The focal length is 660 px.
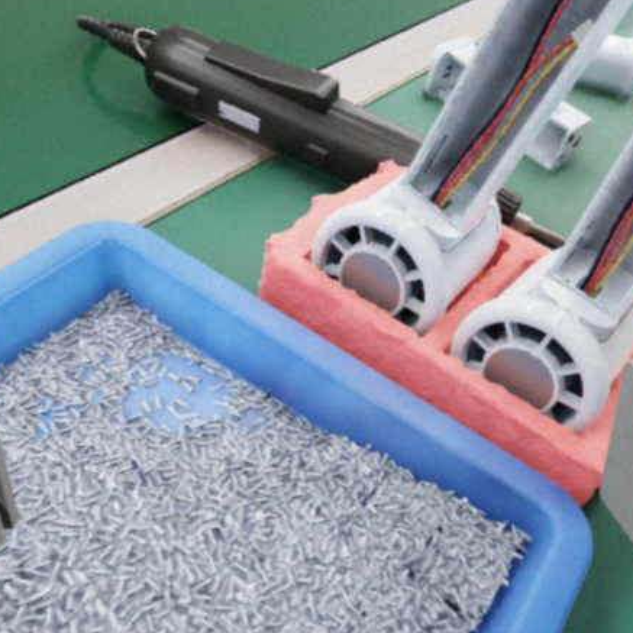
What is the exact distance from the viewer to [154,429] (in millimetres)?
230

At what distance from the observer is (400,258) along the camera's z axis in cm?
23.6

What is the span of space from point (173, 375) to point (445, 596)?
0.126m

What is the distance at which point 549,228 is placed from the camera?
371 mm

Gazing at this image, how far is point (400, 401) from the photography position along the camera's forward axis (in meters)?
0.226

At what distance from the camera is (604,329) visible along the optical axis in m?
0.208

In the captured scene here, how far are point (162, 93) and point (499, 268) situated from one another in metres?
0.203

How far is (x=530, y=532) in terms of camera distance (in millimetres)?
209

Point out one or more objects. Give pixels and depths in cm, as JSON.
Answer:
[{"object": "black corded screwdriver", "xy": [303, 135], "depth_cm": 34.5}]

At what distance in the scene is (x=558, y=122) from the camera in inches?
15.69

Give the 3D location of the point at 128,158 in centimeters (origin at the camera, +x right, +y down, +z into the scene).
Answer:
(-9.5, -7.5, 35.4)

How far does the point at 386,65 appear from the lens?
1.530ft

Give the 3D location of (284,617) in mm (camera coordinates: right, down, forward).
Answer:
(-9, 90, 182)
